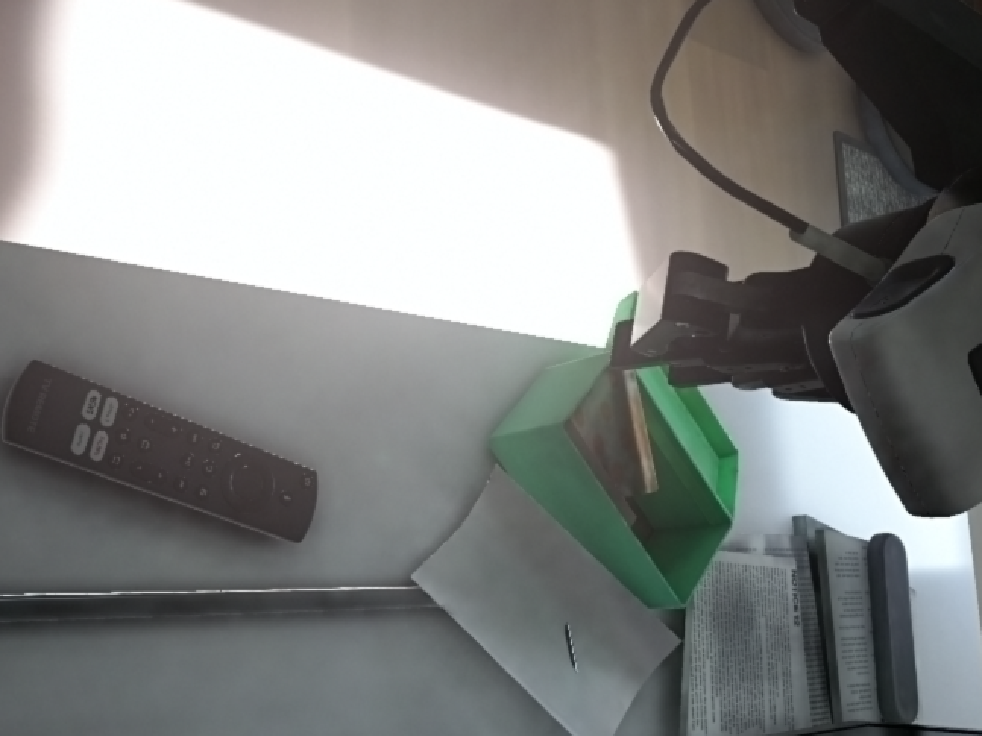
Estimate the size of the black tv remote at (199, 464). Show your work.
Physical size ~ 15.7 cm
Endpoints: (7, 396), (315, 506)
Apparent size = sqrt((315 - 7)**2 + (506 - 396)**2) = 327 px
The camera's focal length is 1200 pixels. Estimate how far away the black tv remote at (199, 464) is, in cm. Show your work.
Distance = focal length * physical size / apparent size = 1200 * 15.7 / 327 = 57.6 cm
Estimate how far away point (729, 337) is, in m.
0.47
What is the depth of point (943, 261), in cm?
34.7
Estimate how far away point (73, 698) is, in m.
0.52
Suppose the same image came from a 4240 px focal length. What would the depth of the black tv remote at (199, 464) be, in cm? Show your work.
Distance = focal length * physical size / apparent size = 4240 * 15.7 / 327 = 203.6 cm
